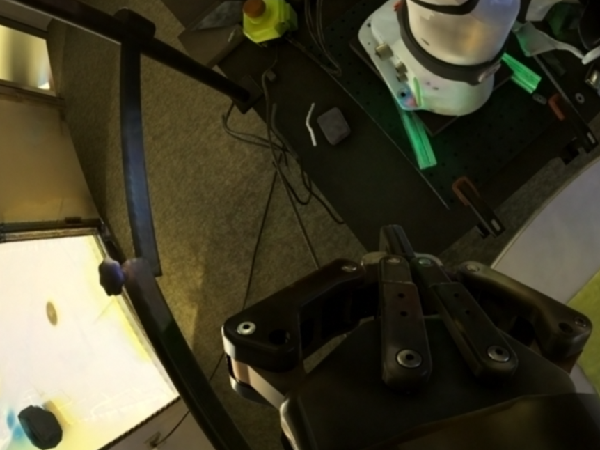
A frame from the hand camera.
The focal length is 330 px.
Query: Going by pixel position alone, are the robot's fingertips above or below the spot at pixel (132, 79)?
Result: Below
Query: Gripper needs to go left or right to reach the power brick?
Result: left
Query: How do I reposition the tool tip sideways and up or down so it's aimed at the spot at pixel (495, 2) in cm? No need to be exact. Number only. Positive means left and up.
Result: [-10, 17]
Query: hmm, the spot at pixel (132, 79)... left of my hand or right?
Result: left
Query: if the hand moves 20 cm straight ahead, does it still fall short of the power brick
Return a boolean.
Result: True
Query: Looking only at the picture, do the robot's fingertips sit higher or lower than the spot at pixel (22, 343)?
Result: Higher
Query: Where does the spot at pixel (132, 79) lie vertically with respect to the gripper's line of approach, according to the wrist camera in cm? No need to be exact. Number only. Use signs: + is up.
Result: 11
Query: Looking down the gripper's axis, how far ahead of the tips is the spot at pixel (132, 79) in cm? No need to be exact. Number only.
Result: 16
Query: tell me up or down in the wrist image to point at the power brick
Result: up
